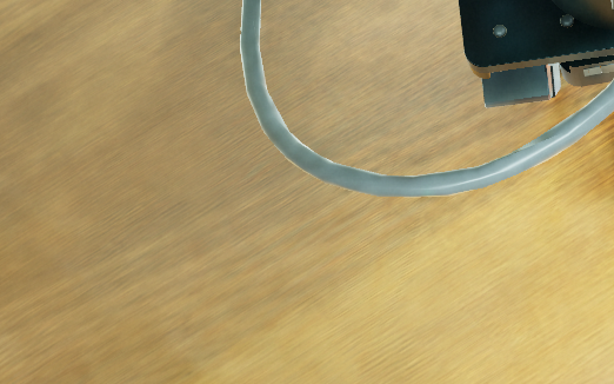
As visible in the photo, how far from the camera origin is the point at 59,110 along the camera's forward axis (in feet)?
1.909

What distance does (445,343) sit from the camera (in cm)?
50.4

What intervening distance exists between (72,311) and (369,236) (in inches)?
4.29

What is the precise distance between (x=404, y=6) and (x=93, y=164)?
0.131 meters

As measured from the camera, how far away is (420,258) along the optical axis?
521mm

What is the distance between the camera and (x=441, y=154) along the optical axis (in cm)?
53.9

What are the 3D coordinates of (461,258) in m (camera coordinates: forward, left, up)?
(0.518, -0.053, -0.023)

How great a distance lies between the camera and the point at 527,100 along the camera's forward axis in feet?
1.540

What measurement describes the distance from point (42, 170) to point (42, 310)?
0.058 metres

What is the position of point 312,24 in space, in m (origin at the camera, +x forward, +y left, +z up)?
(0.578, -0.002, 0.064)

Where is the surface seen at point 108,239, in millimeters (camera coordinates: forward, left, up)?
(550, 72, -17)

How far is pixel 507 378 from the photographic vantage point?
1.620ft

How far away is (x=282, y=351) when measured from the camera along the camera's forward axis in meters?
0.515

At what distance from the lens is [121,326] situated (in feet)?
1.744

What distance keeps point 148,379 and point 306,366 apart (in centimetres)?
5.5

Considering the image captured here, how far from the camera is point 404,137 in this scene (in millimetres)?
546

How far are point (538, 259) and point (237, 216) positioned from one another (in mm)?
109
